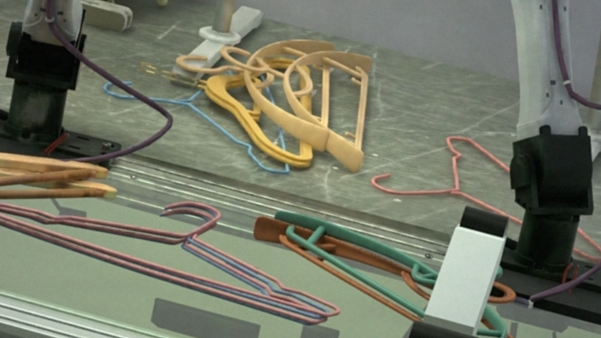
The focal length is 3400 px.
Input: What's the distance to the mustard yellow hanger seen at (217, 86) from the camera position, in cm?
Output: The estimated depth of the mustard yellow hanger seen at (217, 86) from the camera is 424 cm.
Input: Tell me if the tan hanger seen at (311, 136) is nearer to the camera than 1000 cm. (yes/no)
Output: Yes.
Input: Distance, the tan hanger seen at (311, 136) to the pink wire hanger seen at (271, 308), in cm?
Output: Measured point to point, the tan hanger seen at (311, 136) and the pink wire hanger seen at (271, 308) are 58 cm apart.
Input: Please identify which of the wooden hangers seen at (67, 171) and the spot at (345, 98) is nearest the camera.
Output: Measured from the camera, the closer of the wooden hangers seen at (67, 171) and the spot at (345, 98) is the wooden hangers seen at (67, 171).
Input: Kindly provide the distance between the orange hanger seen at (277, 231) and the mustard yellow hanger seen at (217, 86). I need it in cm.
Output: The Euclidean distance from the orange hanger seen at (277, 231) to the mustard yellow hanger seen at (217, 86) measures 49 cm.
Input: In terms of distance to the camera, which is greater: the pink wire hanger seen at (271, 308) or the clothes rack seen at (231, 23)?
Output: Of the pair the pink wire hanger seen at (271, 308) and the clothes rack seen at (231, 23), the one farther out is the clothes rack.
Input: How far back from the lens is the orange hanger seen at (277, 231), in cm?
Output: In this image, the depth of the orange hanger seen at (277, 231) is roughly 379 cm.
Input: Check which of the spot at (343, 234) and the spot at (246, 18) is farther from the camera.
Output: Seen from the camera, of the spot at (343, 234) and the spot at (246, 18) the further one is the spot at (246, 18).
